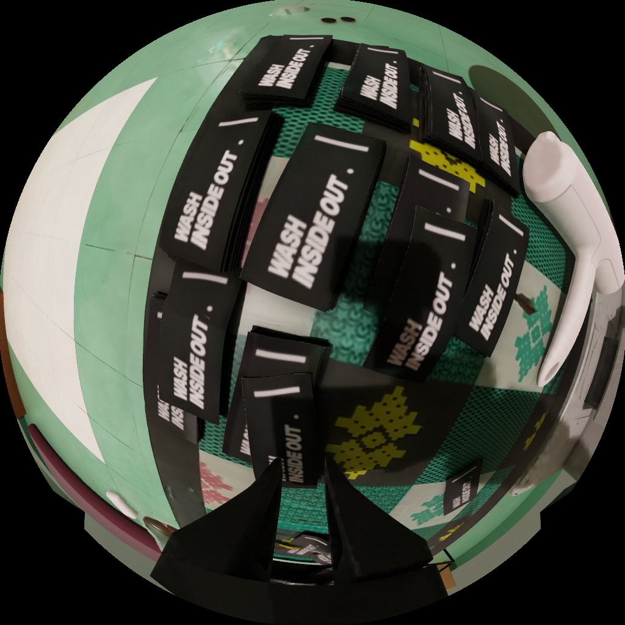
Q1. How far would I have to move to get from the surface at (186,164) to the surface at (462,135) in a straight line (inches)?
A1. 6.7 inches

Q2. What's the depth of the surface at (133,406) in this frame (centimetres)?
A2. 39.7 centimetres

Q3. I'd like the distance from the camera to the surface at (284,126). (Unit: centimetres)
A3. 9.0 centimetres

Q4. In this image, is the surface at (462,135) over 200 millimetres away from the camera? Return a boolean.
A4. false

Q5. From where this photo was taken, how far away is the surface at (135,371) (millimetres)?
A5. 382 millimetres

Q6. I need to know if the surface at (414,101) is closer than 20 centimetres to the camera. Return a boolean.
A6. true

